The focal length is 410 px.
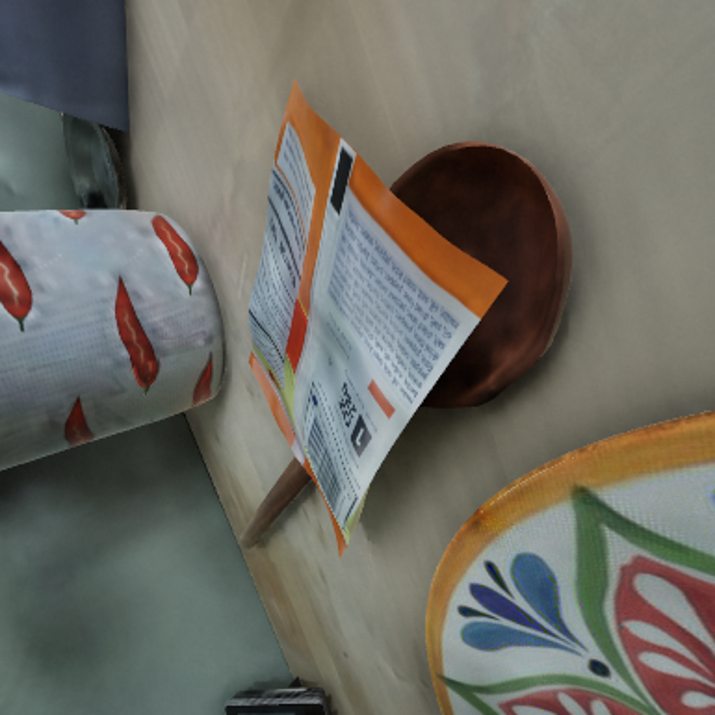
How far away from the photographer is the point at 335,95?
6.61 inches

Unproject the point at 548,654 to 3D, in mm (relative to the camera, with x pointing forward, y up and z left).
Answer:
(132, -107, -67)

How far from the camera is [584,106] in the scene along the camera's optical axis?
0.12m

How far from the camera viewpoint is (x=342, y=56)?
0.16m

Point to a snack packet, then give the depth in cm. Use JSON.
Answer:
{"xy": [370, 307], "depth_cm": 11.3}

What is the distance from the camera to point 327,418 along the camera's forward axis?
146 millimetres

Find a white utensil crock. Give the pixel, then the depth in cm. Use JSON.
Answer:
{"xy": [108, 333], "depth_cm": 21.2}

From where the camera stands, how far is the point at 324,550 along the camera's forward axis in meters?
0.24

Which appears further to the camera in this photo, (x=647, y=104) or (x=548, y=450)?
(x=548, y=450)

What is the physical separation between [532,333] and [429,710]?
22.2 cm

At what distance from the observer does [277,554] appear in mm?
294

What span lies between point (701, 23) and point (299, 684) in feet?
1.48

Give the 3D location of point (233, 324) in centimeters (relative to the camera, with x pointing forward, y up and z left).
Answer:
(25.8, 1.5, 7.9)

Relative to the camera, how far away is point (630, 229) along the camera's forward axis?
11.2 cm

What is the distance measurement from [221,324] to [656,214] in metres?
0.22

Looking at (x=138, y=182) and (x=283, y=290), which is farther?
(x=138, y=182)

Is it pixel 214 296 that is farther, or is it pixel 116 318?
pixel 214 296

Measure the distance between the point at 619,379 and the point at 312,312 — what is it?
0.09 metres

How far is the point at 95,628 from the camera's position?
268 millimetres
